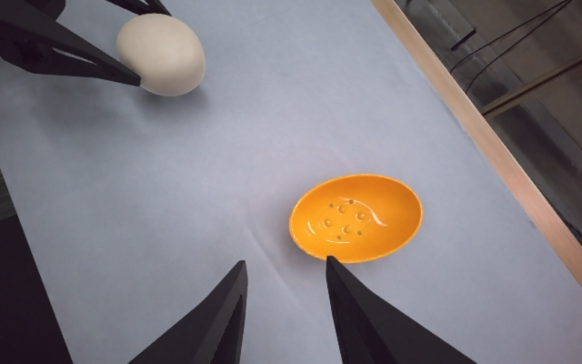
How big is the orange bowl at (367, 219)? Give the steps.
Actual size ≈ 12.6 cm
Edge pixels: (289, 218), (421, 218)
Size in pixels = 421 - 289 = 132 px
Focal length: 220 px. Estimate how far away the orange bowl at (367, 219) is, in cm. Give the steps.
Depth = focal length * actual size / size in pixels = 220 * 12.6 / 132 = 21.0 cm
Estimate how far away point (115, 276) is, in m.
0.20
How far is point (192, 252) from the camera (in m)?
0.21
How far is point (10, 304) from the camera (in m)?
0.43
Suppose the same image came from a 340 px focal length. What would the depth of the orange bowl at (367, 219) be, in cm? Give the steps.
Depth = focal length * actual size / size in pixels = 340 * 12.6 / 132 = 32.5 cm
